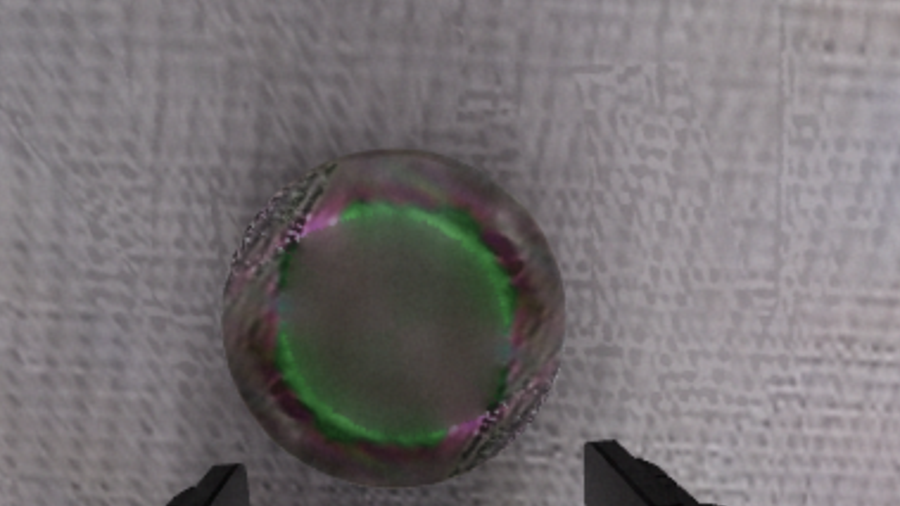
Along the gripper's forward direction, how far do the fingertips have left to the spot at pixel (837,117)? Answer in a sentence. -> The approach depth from the fingertips to the spot at pixel (837,117) is about 2.2 inches.
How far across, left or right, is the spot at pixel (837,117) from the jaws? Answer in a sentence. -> To be in line with the spot at pixel (837,117), the fingertips should slide 5.7 inches to the right.
